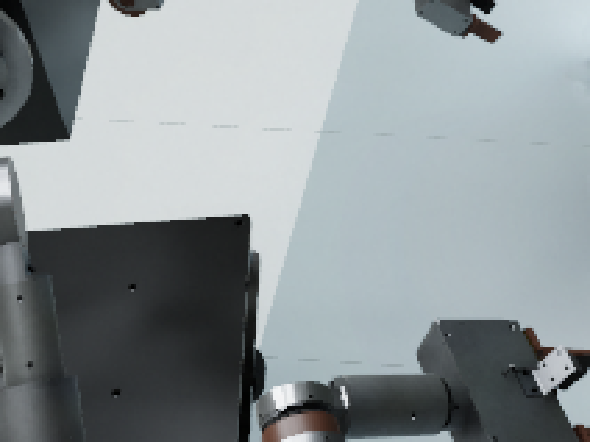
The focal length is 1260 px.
**between point [15, 293] and point [32, 251] which is further from camera
Reply in plain English.**
Point [32, 251] is the more distant one.

**Estimate depth: point [446, 390]. Reply in plain English.**
The camera is 1004 mm from point [446, 390].

**the depth at point [123, 307]? Reply in plain English.**
Its depth is about 1984 mm.

**How much depth separates point [57, 371] from point [471, 23]? Reply in plain English.**
Point [471, 23] sits 884 mm further back.

